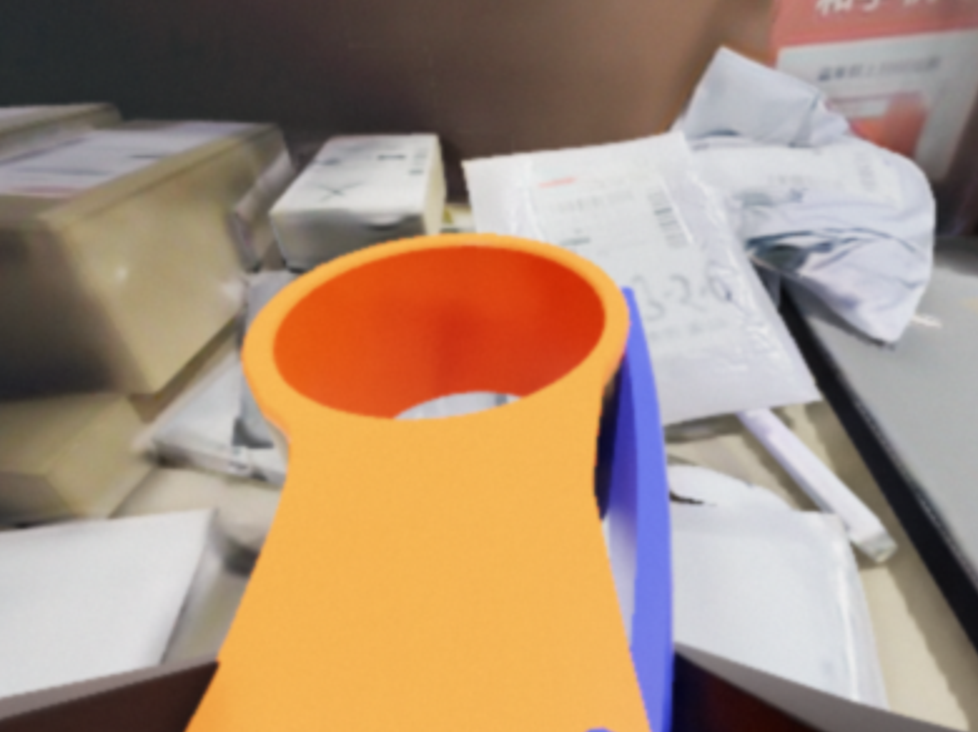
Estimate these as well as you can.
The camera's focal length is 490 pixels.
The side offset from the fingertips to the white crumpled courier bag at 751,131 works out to 15.3 centimetres right.
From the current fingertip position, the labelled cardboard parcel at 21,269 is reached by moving 17.5 centimetres left, 7.6 centimetres up and 10.5 centimetres forward.
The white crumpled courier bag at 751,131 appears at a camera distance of 34.0 centimetres.
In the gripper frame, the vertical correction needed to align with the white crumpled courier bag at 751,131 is 20.4 centimetres up.
